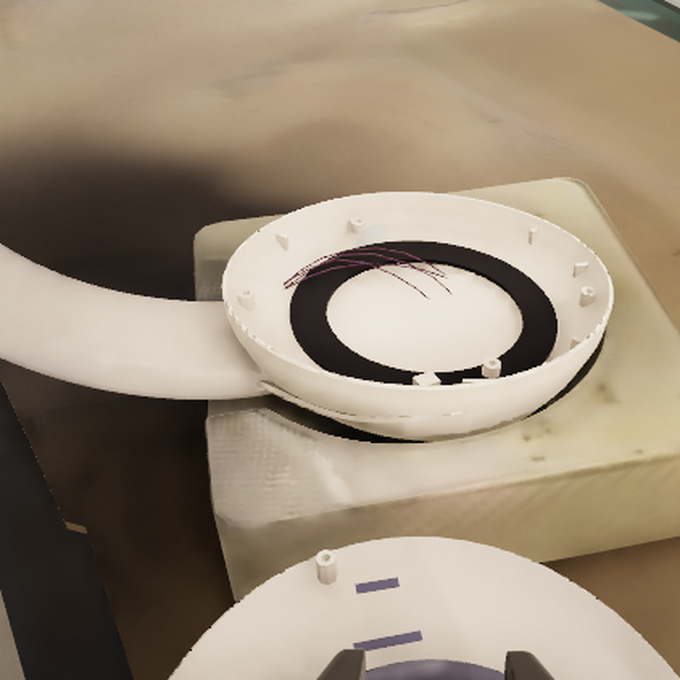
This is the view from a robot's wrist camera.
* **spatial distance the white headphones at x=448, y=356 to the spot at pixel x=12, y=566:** 0.11 m.
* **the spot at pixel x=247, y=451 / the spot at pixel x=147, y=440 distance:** 0.06 m.
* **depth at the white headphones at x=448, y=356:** 0.22 m.
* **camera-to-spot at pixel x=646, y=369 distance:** 0.21 m.
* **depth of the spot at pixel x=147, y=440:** 0.25 m.
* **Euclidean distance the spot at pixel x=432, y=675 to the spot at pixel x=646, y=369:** 0.11 m.
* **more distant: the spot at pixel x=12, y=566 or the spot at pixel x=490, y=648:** The spot at pixel x=12, y=566.
